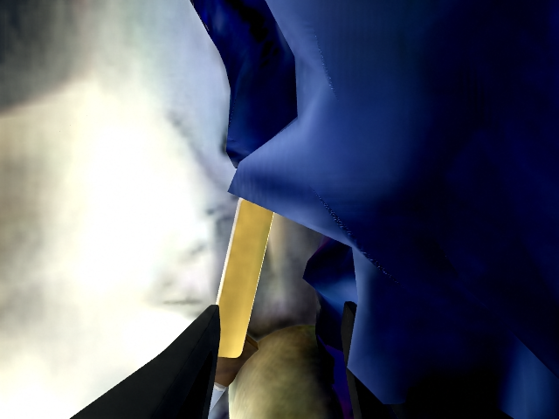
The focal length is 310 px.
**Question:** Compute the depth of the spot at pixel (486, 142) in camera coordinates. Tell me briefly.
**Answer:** Around 2.9 cm.

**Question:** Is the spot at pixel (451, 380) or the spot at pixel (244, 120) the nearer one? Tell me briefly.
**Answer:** The spot at pixel (451, 380), I think.

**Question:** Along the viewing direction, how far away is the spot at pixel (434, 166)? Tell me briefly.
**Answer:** Around 3.7 cm.

